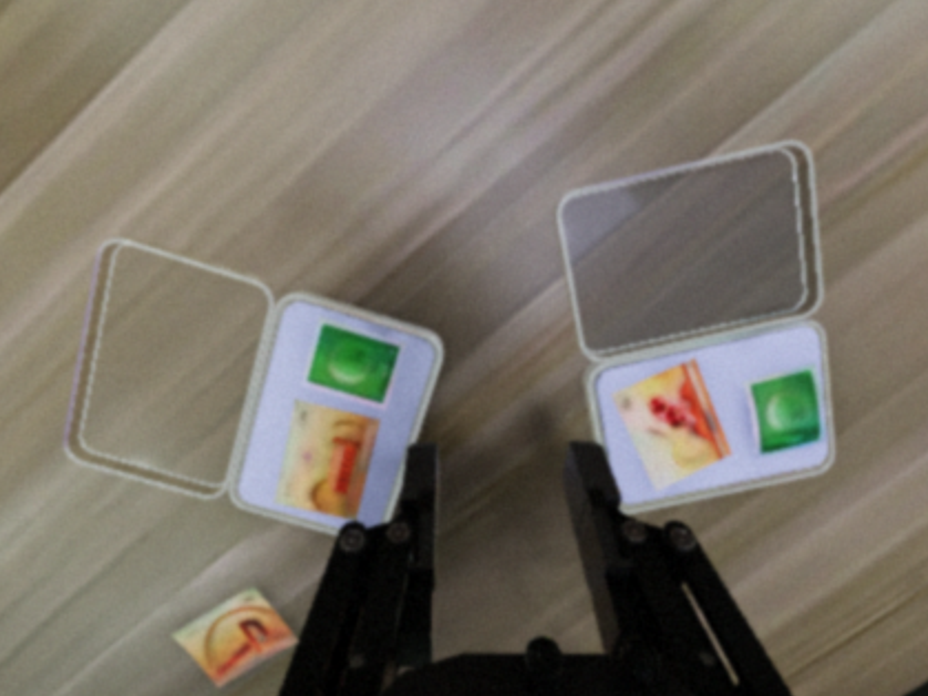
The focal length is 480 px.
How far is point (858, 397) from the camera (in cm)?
17.3
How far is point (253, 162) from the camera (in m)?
0.155
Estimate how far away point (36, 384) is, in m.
0.168
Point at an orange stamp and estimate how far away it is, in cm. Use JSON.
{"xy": [339, 442], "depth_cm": 16.5}
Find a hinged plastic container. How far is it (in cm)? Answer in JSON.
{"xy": [204, 411], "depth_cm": 16.9}
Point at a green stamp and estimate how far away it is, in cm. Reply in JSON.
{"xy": [342, 364], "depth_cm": 15.9}
